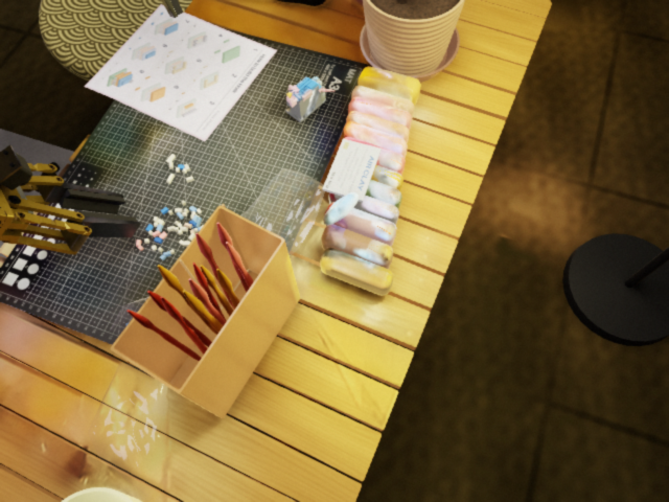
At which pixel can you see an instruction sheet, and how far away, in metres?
[164, 74], 0.700 metres

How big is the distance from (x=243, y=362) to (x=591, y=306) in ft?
1.944

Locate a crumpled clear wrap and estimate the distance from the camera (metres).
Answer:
[139,420], 0.502 metres

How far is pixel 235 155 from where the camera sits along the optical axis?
64.4 cm

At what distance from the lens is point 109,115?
2.220 feet

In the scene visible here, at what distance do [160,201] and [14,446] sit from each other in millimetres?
292

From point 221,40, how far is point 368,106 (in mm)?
246

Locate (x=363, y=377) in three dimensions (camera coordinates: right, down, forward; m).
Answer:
(0.029, 0.127, 0.530)

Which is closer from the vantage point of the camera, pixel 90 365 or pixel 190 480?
pixel 190 480

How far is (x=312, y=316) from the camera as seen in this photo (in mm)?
559

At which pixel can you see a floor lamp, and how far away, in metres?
[624,273], 0.841 metres

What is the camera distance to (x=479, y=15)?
73.3 centimetres

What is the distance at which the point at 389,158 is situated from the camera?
23.52 inches

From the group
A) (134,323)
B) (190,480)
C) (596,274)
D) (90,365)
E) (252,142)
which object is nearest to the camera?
(134,323)

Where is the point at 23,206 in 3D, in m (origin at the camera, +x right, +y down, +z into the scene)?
(-0.278, -0.040, 0.468)

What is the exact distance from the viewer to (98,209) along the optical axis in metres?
0.577

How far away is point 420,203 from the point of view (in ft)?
2.011

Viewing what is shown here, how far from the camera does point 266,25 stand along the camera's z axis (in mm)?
742

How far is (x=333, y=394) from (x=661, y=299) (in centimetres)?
59.7

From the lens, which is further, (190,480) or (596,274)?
(596,274)
